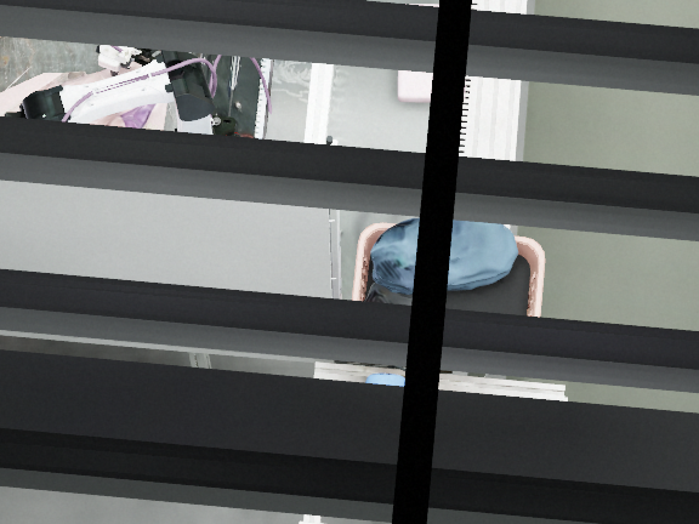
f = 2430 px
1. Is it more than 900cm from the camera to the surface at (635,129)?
No.
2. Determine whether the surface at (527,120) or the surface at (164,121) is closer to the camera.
The surface at (164,121).
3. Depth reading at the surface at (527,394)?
Approximately 433cm.
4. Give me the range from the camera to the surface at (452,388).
Approximately 434cm.
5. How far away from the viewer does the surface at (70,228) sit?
Approximately 384cm.
